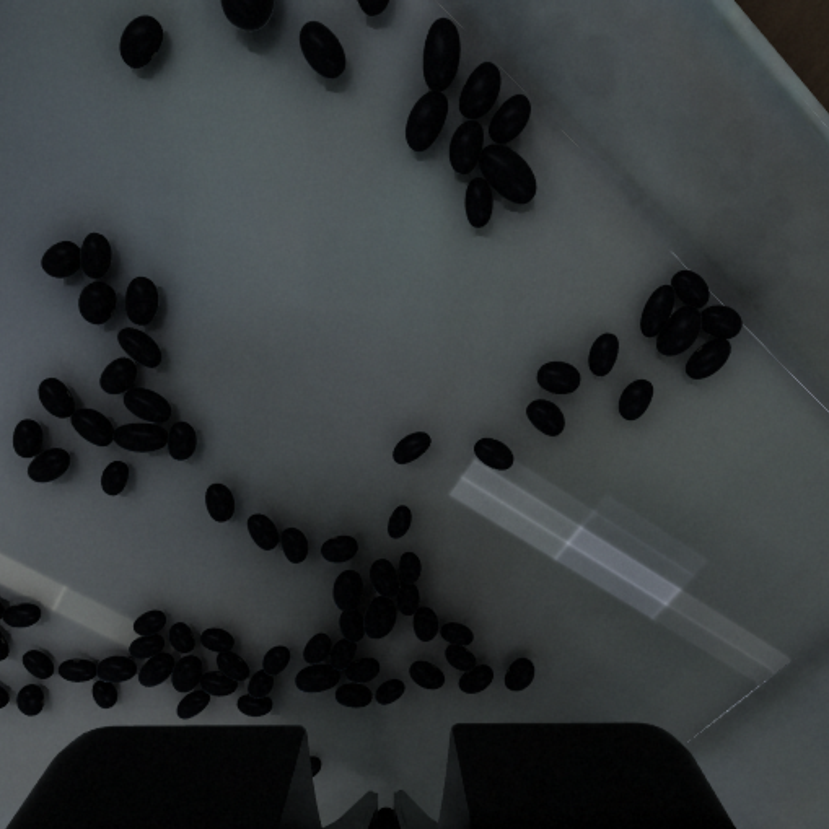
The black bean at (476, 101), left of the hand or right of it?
right
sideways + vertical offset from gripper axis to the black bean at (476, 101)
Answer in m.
right 0.018 m and up 0.155 m
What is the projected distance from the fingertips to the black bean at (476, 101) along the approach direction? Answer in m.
0.005 m
